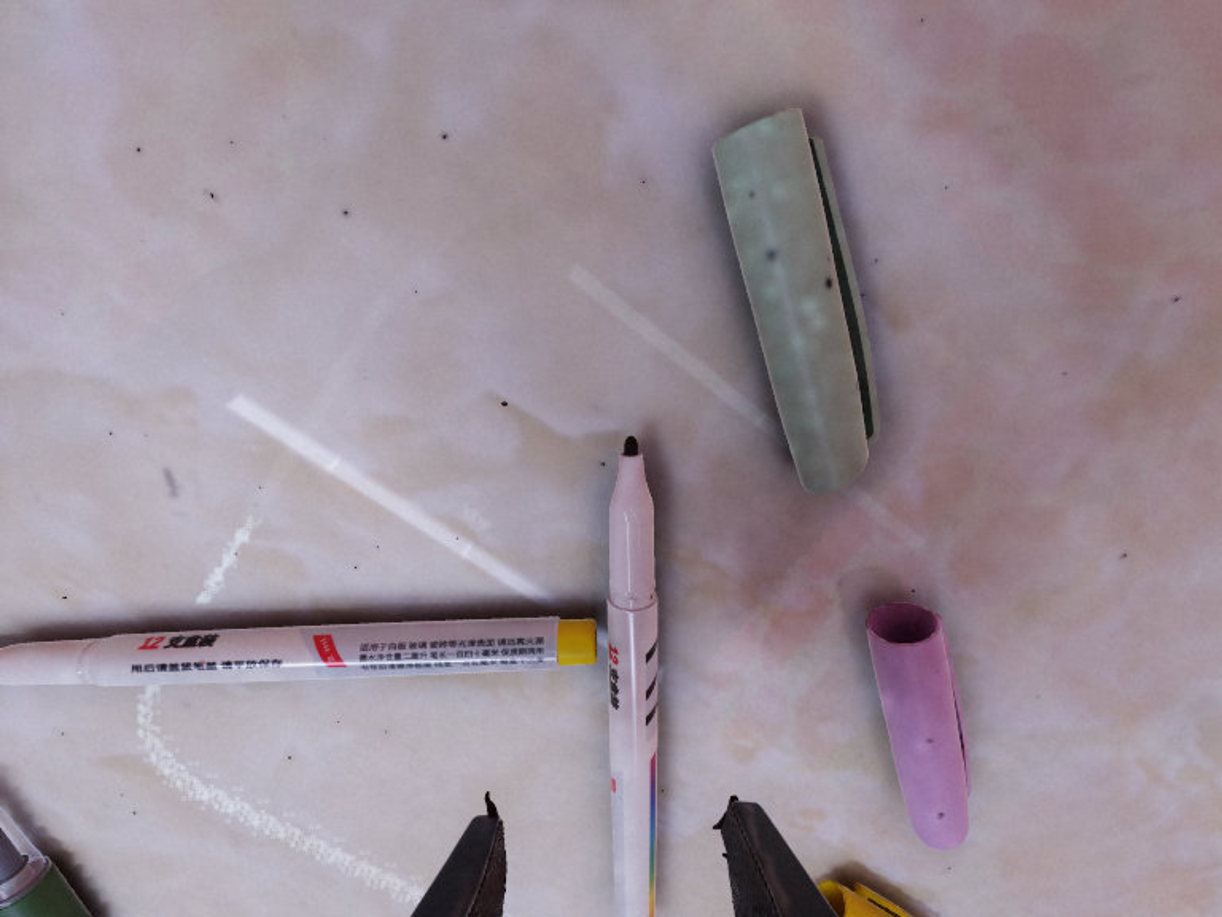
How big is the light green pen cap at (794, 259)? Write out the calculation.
Real size ≈ 5.6 cm
Edges: (760, 119), (850, 482)
Size in pixels = √((850 - 760)² + (482 - 119)²) = 374 px
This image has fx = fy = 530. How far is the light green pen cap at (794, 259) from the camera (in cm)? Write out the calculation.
Depth = focal length · real size / size in pixels = 530 · 5.6 / 374 = 7.9 cm
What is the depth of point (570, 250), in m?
0.090
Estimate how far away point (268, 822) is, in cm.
13.2
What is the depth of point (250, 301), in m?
0.093
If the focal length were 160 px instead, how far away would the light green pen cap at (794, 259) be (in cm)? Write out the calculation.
Depth = focal length · real size / size in pixels = 160 · 5.6 / 374 = 2.4 cm
